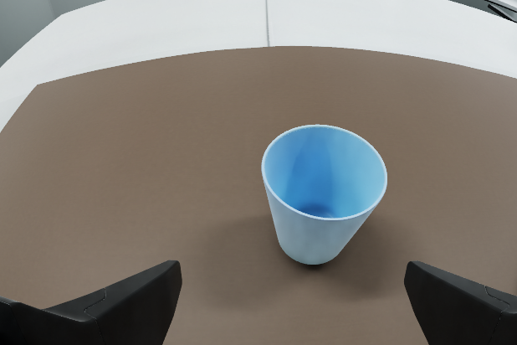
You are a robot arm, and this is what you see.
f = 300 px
<question>What is the depth gap between the gripper fingertips and the light blue cup at column 306, row 207, along the approach direction only?
A) 296 mm B) 70 mm C) 608 mm D) 144 mm</question>
<answer>D</answer>
<question>So is the light blue cup at column 306, row 207 left of the fingers, or right of them?
A) left B) right</question>
<answer>B</answer>
<question>In this image, how far are the gripper's fingertips from the point at column 207, row 322?
A) 122 mm B) 180 mm C) 82 mm D) 266 mm</question>
<answer>A</answer>
<question>Compute the distance along the gripper's forward axis from the finger tips to the point at column 501, row 239.
A) 122 mm B) 557 mm C) 261 mm D) 1189 mm</question>
<answer>A</answer>
<question>teleop check: sideways distance from claw to the point at column 501, row 239?
A) right: 218 mm B) left: 218 mm</question>
<answer>A</answer>
<question>How close are the fingertips to the point at column 171, row 237, distance-wise?
A) 162 mm B) 36 mm C) 59 mm D) 98 mm</question>
<answer>A</answer>
